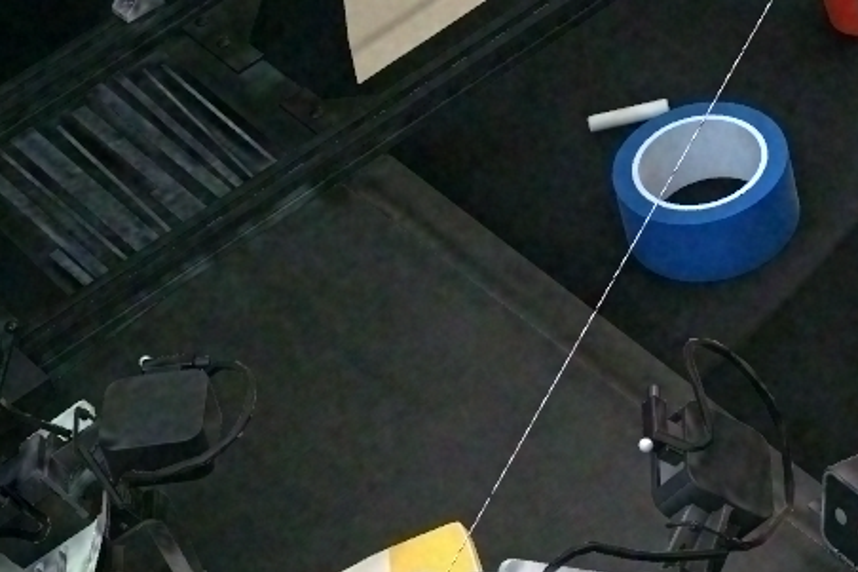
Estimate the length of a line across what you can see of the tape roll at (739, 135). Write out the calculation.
True span ≈ 10.0 cm
Edges: (621, 213), (791, 170)
Span in the image = √((791 − 621)² + (213 − 170)²) = 175 px
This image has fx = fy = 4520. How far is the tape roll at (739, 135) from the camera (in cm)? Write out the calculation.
Depth = focal length × true span ÷ span in the image = 4520 × 10.0 ÷ 175 = 258.3 cm
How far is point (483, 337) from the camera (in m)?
2.30
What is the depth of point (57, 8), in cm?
247.2
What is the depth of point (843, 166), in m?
2.63
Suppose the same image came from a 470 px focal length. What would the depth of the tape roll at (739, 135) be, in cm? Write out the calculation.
Depth = focal length × true span ÷ span in the image = 470 × 10.0 ÷ 175 = 26.9 cm
